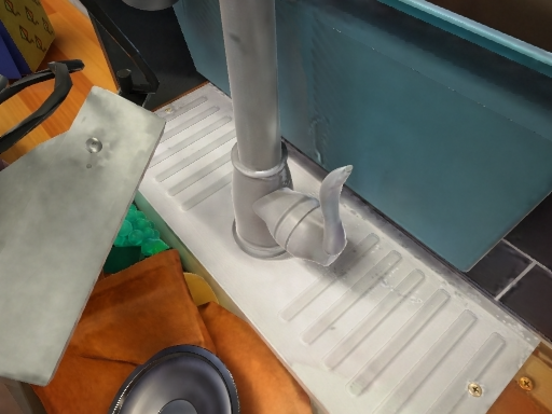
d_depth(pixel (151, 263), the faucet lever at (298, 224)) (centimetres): 7.5
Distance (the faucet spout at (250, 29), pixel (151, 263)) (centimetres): 18.6
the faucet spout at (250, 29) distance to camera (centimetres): 14.2
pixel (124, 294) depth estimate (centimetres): 26.4
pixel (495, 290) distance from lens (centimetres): 22.7
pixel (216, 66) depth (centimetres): 26.3
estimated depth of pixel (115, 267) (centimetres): 33.6
